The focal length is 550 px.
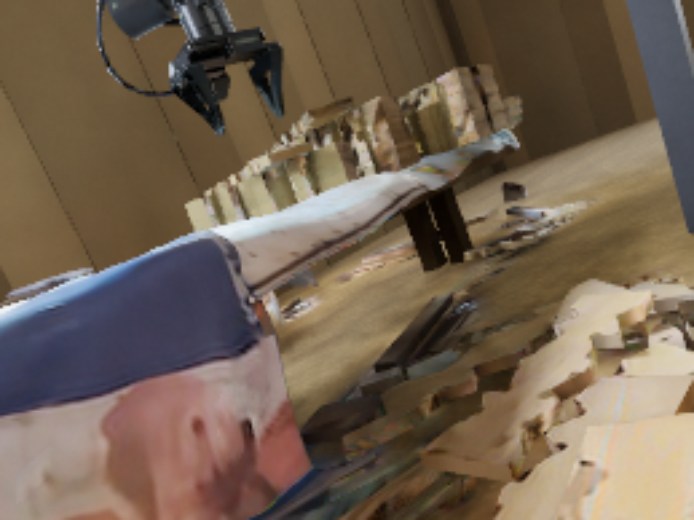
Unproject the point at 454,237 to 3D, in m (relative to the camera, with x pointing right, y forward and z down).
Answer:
(0.223, 1.103, -0.036)

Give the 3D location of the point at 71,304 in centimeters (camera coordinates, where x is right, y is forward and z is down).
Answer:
(-15.3, 31.3, 2.8)

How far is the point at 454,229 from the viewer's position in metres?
1.10

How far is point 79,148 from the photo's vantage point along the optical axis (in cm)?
146.0

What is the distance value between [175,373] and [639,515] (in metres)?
0.25

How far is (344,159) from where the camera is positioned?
2.308ft

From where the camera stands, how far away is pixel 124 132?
1.57m

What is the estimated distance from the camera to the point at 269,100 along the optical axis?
0.74 m

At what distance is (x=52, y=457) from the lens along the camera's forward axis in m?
0.26

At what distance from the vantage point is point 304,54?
2.17 meters

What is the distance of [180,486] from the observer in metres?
0.29

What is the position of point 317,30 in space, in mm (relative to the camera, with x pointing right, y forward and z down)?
(-102, 2248, -875)

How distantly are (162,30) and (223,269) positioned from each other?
1573mm

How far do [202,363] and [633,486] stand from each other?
0.801ft

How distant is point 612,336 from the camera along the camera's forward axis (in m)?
0.38
